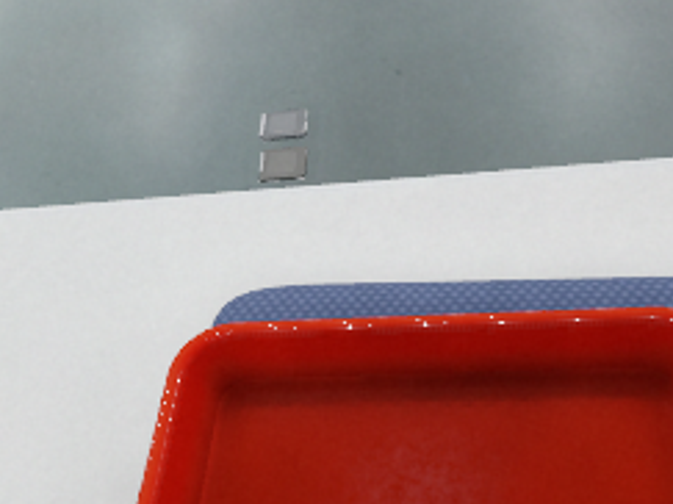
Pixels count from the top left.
Q1. Depth-wise, which is further back, pixel (184,261) or pixel (610,447)?
a: pixel (184,261) b: pixel (610,447)
A1. a: pixel (184,261)

Q2. Distance of pixel (499,336) relative to pixel (610,447)?
a: 7.0 cm b: 3.6 cm
A2. a: 7.0 cm

Q3. What's the depth of pixel (499,336) in this frame?
a: 16.3 cm b: 31.6 cm
A3. b: 31.6 cm

Q4. Which one is closer up, pixel (641,292) or pixel (270,270)?
a: pixel (270,270) b: pixel (641,292)
A4. b: pixel (641,292)

